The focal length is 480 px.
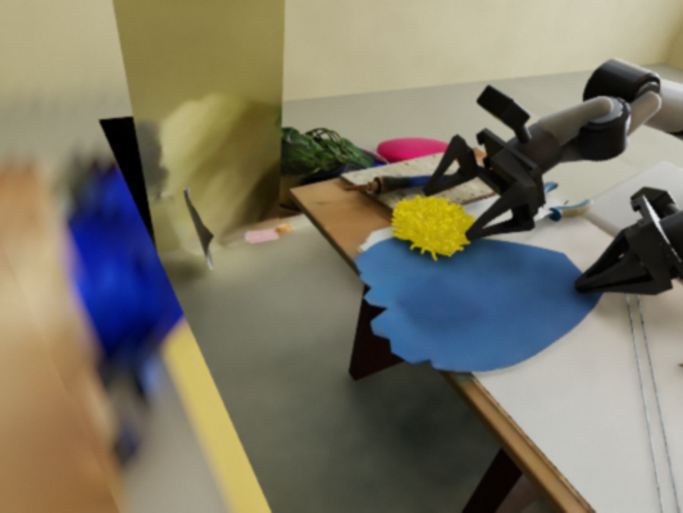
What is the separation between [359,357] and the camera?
0.731 m

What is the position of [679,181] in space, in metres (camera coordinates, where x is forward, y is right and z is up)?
(1.048, 0.765, 0.170)

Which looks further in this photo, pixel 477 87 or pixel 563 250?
pixel 477 87

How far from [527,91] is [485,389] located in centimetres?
190.1

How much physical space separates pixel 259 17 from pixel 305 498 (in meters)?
0.726

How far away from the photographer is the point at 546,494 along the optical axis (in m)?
0.348

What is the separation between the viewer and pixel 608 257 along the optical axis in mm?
504

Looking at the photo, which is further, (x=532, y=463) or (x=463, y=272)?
(x=463, y=272)

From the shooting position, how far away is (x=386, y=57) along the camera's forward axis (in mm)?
1716

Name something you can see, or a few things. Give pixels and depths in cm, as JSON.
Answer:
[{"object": "white board", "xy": [590, 448], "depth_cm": 37.3}, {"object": "blue sheet", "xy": [472, 332], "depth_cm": 45.4}, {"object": "yellow pompom", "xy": [422, 217], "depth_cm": 54.5}]

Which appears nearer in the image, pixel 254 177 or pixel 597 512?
pixel 597 512

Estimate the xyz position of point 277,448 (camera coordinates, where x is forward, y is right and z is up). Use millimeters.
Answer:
(671, -90, -269)

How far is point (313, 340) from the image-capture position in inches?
32.56

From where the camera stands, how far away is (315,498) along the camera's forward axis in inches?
24.53

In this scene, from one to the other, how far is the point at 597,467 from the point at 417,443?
1.196 ft

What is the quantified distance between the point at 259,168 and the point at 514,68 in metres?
1.609

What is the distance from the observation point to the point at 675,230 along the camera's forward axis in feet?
1.441

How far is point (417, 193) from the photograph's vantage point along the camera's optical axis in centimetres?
63.3
